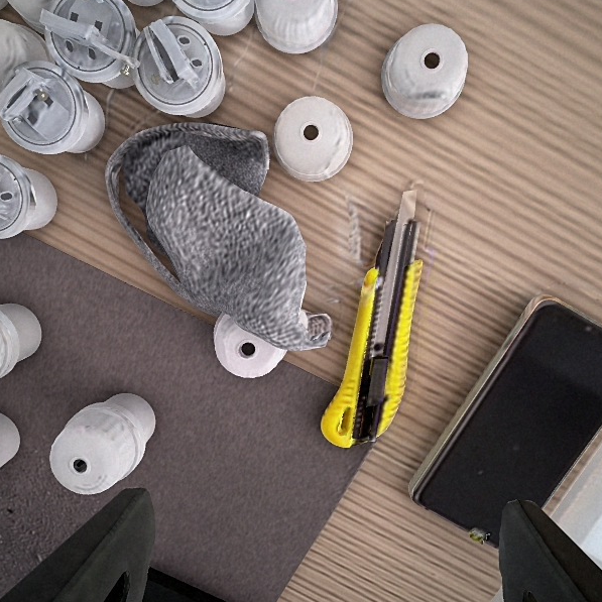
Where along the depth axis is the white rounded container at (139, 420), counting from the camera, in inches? Around 12.3 in.
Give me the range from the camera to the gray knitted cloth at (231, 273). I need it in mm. Around 283 mm.
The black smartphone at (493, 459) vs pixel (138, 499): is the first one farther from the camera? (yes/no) Yes.
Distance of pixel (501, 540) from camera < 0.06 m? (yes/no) No.
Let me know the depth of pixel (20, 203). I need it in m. Around 0.283 m.
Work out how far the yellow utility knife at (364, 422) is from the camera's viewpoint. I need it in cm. Around 31.4 cm.
